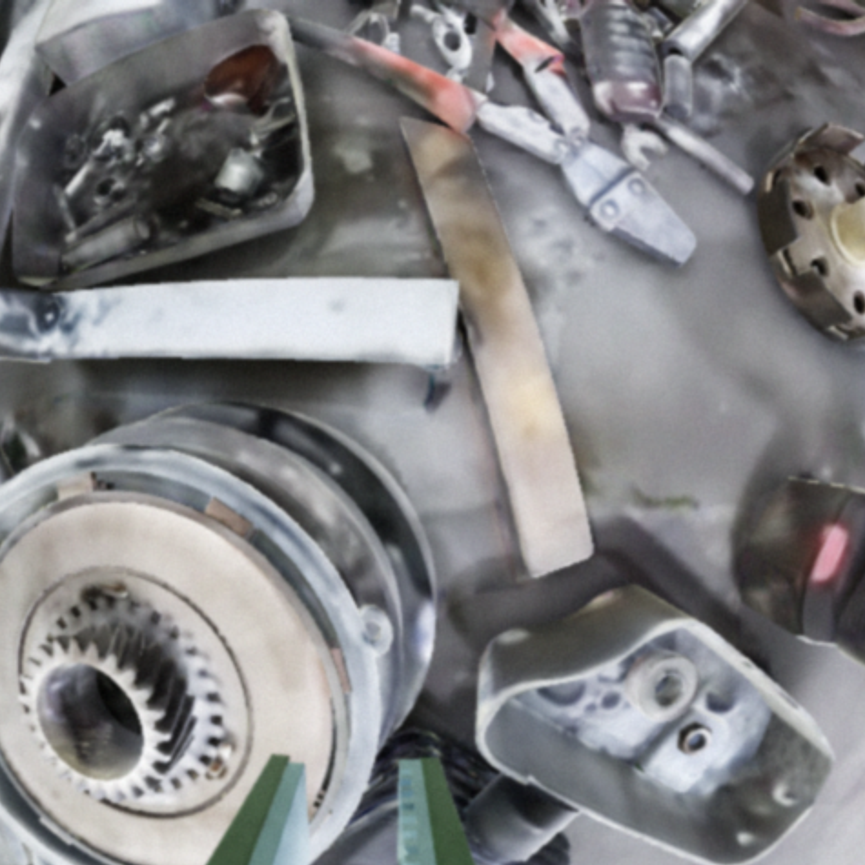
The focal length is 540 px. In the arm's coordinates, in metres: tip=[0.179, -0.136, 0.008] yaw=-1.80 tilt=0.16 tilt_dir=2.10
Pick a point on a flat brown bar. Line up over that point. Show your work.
Flat brown bar: pixel (465, 193)
Going straight down, the gripper lands at: (397, 657)
Gap right in the picture ~ 0.025 m
Gap up in the picture ~ 0.187 m
Picture right, in the arm's axes = (cos(yaw), sin(yaw)) = (cos(-1.80), sin(-1.80)) = (-0.227, -0.974)
Picture up, in the arm's axes = (-sin(yaw), cos(yaw)) = (0.974, -0.227)
Move = gap right * picture right + gap up * picture up = 0.025 * (-0.227, -0.974) + 0.187 * (0.974, -0.227) = (0.176, -0.067) m
Target = tip + move = (0.179, -0.136) + (0.176, -0.067) = (0.355, -0.203) m
Distance to move = sqrt(0.176**2 + (-0.067)**2) = 0.188 m
Lined up to begin with (within 0.02 m)? 0.188 >= 0.02, so no
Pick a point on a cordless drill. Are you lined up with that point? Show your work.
Cordless drill: pixel (803, 569)
Going straight down, the gripper lands at: (397, 657)
Gap right in the picture ~ 0.172 m
Gap up in the picture ~ 0.016 m
Picture right, in the arm's axes = (cos(yaw), sin(yaw)) = (cos(-1.80), sin(-1.80)) = (-0.227, -0.974)
Picture up, in the arm's axes = (-sin(yaw), cos(yaw)) = (0.974, -0.227)
Move = gap right * picture right + gap up * picture up = 0.172 * (-0.227, -0.974) + 0.016 * (0.974, -0.227) = (-0.023, -0.171) m
Target = tip + move = (0.179, -0.136) + (-0.023, -0.171) = (0.156, -0.307) m
Distance to move = sqrt((-0.023)**2 + (-0.171)**2) = 0.173 m
Lined up (within 0.02 m)? 0.173 >= 0.02, so no
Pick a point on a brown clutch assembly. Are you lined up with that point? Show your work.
Brown clutch assembly: pixel (854, 235)
Going straight down, the gripper lands at: (397, 657)
Gap right in the picture ~ 0.235 m
Gap up in the picture ~ 0.177 m
Picture right, in the arm's axes = (cos(yaw), sin(yaw)) = (cos(-1.80), sin(-1.80)) = (-0.227, -0.974)
Picture up, in the arm's axes = (-sin(yaw), cos(yaw)) = (0.974, -0.227)
Move = gap right * picture right + gap up * picture up = 0.235 * (-0.227, -0.974) + 0.177 * (0.974, -0.227) = (0.119, -0.269) m
Target = tip + move = (0.179, -0.136) + (0.119, -0.269) = (0.298, -0.405) m
Distance to move = sqrt(0.119**2 + (-0.269)**2) = 0.294 m
Lined up (within 0.02 m)? 0.294 >= 0.02, so no
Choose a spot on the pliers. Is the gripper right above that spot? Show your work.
Pliers: pixel (587, 183)
Going straight down, the gripper lands at: (397, 657)
Gap right in the picture ~ 0.084 m
Gap up in the picture ~ 0.194 m
Picture right, in the arm's axes = (cos(yaw), sin(yaw)) = (cos(-1.80), sin(-1.80)) = (-0.227, -0.974)
Picture up, in the arm's axes = (-sin(yaw), cos(yaw)) = (0.974, -0.227)
Move = gap right * picture right + gap up * picture up = 0.084 * (-0.227, -0.974) + 0.194 * (0.974, -0.227) = (0.170, -0.126) m
Target = tip + move = (0.179, -0.136) + (0.170, -0.126) = (0.349, -0.262) m
Distance to move = sqrt(0.170**2 + (-0.126)**2) = 0.212 m
Lined up (within 0.02 m)? 0.212 >= 0.02, so no
